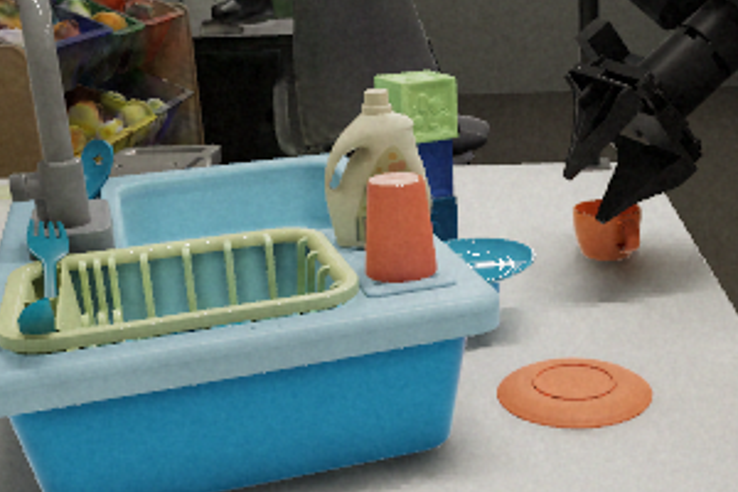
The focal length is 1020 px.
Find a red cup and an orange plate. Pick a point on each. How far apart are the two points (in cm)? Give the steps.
Red cup: at (402, 242), depth ≈ 55.1 cm
Orange plate: at (557, 404), depth ≈ 61.4 cm
Offset in the image plane ≈ 13.1 cm
Depth offset = 61.4 − 55.1 = 6.3 cm
Total distance = √(offset in the image plane² + depth offset²) = √(13.1² + 6.3²) = 14.5 cm
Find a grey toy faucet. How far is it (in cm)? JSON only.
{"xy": [92, 227], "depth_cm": 63.5}
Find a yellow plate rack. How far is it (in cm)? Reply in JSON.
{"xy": [338, 293], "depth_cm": 53.1}
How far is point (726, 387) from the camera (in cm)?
64.7
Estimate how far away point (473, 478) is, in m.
0.552
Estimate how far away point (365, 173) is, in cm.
60.3
